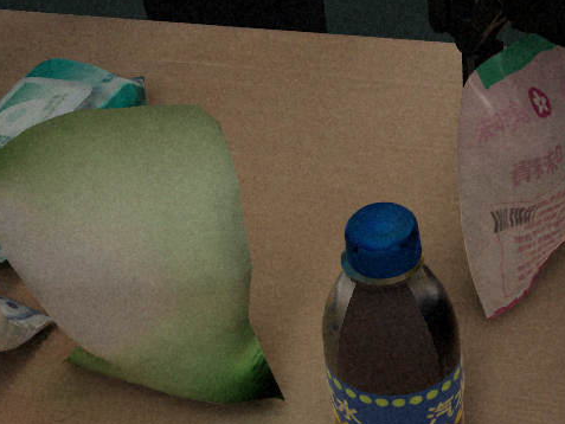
The cola bottle at (374, 336) — depth?
A. 41cm
B. 28cm
C. 59cm
D. 20cm
Answer: A.
How far away does the spot at pixel (520, 377) sit from the point where this was shot?
A. 78cm
B. 24cm
C. 36cm
D. 53cm
Answer: D.
Length of the straight line joining the cola bottle at (374, 336) and the spot at pixel (440, 315)? Round it.
Answer: 3cm
